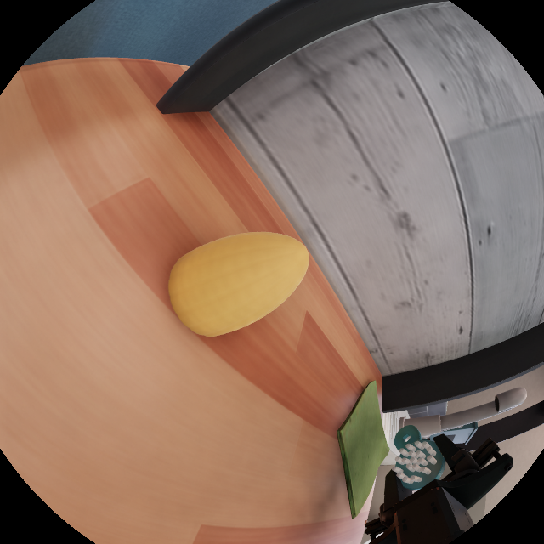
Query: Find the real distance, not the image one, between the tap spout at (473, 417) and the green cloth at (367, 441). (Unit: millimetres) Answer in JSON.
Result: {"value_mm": 275}
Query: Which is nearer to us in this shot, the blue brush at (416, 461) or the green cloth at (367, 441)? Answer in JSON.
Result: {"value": "blue brush"}
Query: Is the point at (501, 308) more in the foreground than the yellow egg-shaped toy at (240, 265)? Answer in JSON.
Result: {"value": false}
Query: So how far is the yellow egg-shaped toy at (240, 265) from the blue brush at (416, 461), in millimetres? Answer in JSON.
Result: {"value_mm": 177}
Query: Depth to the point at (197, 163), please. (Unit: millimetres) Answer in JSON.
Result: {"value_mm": 99}
